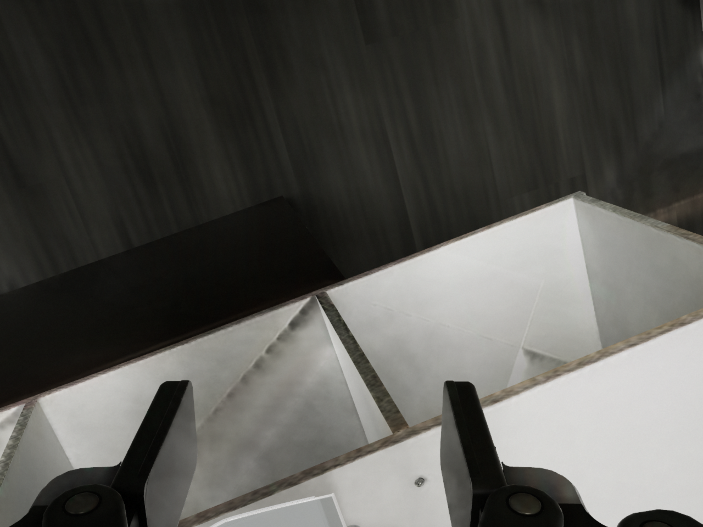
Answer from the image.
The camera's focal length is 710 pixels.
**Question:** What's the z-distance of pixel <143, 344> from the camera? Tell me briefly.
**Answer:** In camera coordinates, pixel <143, 344> has a depth of 77.6 cm.

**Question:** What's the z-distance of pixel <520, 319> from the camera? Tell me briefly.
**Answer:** In camera coordinates, pixel <520, 319> has a depth of 79.9 cm.

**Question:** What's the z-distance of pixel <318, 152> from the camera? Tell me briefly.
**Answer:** In camera coordinates, pixel <318, 152> has a depth of 124.4 cm.

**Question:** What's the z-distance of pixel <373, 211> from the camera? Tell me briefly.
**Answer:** In camera coordinates, pixel <373, 211> has a depth of 129.6 cm.

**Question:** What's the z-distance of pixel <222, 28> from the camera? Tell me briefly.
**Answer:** In camera coordinates, pixel <222, 28> has a depth of 115.3 cm.

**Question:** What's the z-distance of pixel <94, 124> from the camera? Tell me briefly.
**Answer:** In camera coordinates, pixel <94, 124> has a depth of 114.9 cm.

